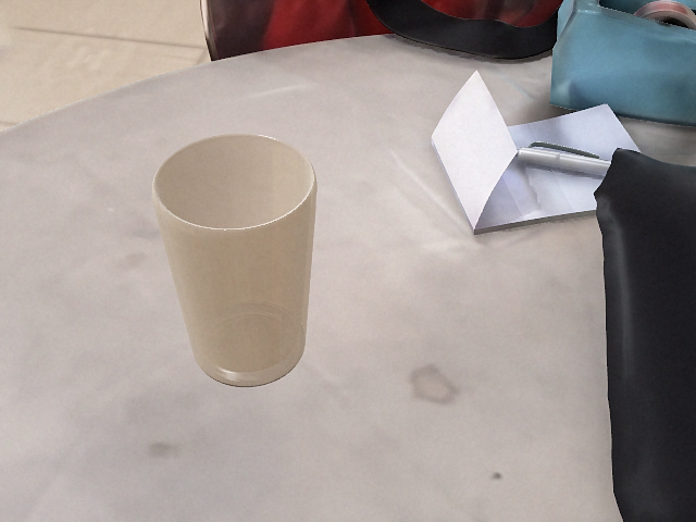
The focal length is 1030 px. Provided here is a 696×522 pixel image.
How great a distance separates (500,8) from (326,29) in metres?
0.131

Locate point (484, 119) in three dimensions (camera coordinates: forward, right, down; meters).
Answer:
(0.573, 0.076, -0.079)

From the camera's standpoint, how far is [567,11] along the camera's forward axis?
2.127 feet

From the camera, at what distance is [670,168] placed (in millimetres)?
535

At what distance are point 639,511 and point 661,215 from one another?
16.7 cm

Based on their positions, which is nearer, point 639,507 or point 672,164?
point 639,507

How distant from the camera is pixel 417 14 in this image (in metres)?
0.715

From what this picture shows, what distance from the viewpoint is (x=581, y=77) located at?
2.068 ft

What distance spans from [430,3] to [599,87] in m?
0.174

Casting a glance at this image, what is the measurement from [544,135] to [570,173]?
0.039 metres

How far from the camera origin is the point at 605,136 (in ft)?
2.021

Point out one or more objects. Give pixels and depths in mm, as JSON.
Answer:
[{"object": "translucent beige cup", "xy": [256, 295], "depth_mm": 429}, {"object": "silver pen", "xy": [599, 166], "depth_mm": 581}]

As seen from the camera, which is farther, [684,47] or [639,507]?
[684,47]

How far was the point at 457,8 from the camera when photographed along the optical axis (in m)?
0.758

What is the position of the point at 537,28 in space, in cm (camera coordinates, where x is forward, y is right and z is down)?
(70.1, 12.9, -15.8)

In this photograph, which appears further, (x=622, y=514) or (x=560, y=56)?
(x=560, y=56)

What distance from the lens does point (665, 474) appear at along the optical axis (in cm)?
38.5

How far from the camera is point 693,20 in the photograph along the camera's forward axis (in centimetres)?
61.9
